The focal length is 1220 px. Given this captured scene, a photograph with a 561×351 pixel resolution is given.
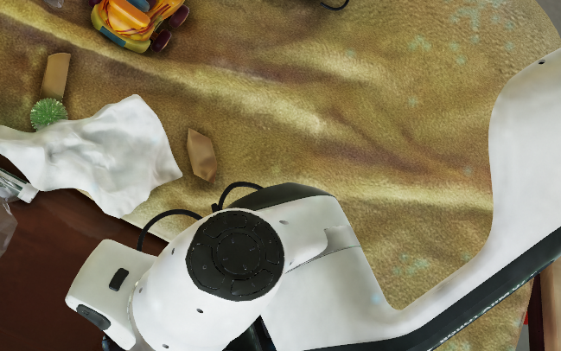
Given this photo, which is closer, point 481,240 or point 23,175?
point 23,175

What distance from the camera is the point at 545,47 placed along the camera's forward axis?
1647mm

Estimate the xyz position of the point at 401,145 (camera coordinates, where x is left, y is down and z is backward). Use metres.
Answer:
(-0.146, -0.036, -1.470)

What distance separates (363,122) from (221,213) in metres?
0.60

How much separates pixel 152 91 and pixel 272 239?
531mm

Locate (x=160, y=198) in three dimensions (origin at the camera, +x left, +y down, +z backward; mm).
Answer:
(129, 25, -1313)

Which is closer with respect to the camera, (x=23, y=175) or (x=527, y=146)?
(x=527, y=146)

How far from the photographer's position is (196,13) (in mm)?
1432

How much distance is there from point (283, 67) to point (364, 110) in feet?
0.37

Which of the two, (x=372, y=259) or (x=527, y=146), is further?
(x=372, y=259)

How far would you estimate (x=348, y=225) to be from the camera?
0.99 meters

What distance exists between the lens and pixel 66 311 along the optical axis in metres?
1.23

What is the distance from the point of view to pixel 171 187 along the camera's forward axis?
1.33 m

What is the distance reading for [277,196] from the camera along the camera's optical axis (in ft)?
3.12

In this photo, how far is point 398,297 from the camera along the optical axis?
4.536 feet

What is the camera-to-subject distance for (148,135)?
1308 millimetres

